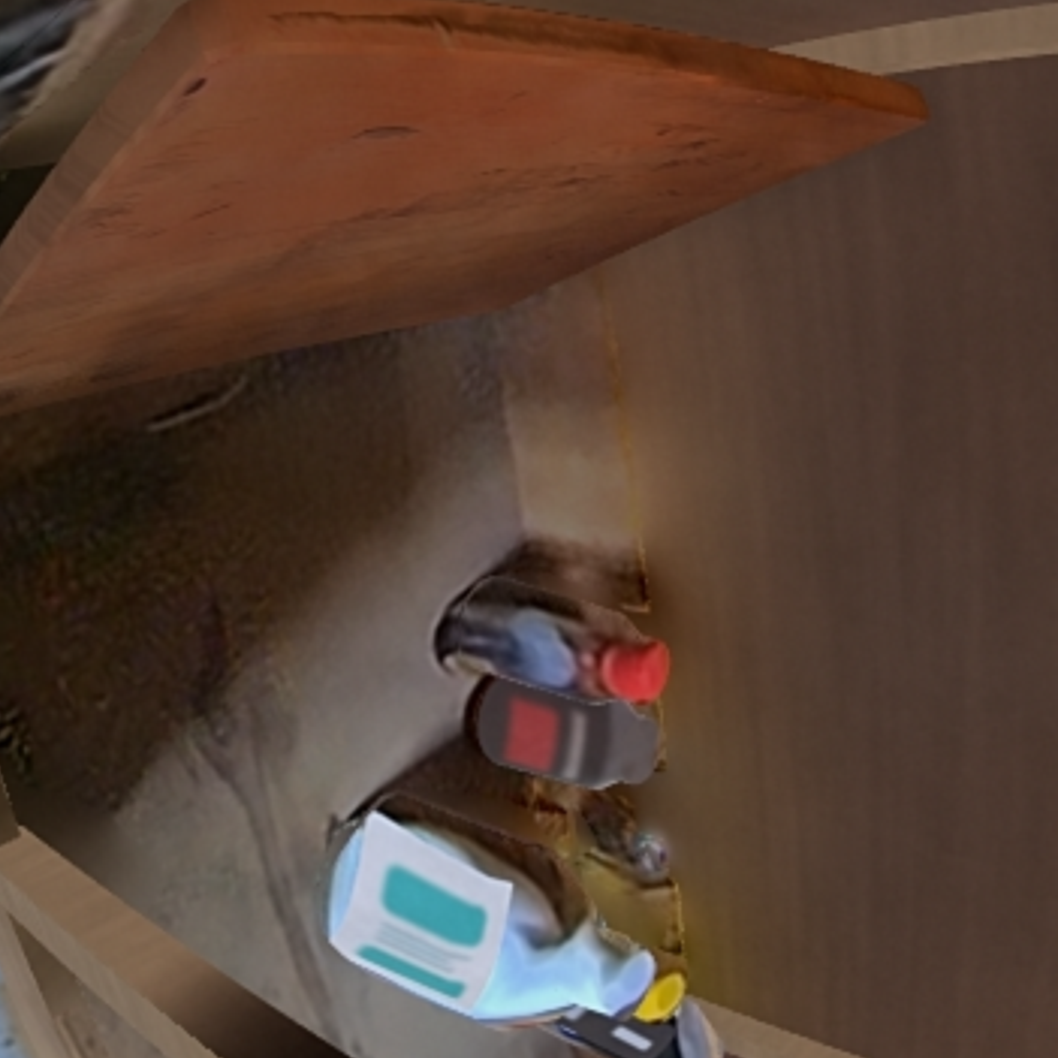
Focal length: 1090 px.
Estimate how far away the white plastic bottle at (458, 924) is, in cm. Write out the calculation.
Real span ≈ 11.6 cm
Opposite edges: (426, 1000), (500, 828)
Apparent span = √((500 − 426)² + (1000 − 828)²) = 187 px
Distance = focal length × real span ÷ apparent span = 1090 × 11.6 ÷ 187 = 67.6 cm
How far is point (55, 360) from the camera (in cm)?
42.7
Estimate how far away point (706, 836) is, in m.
0.76
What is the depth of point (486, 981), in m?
0.59
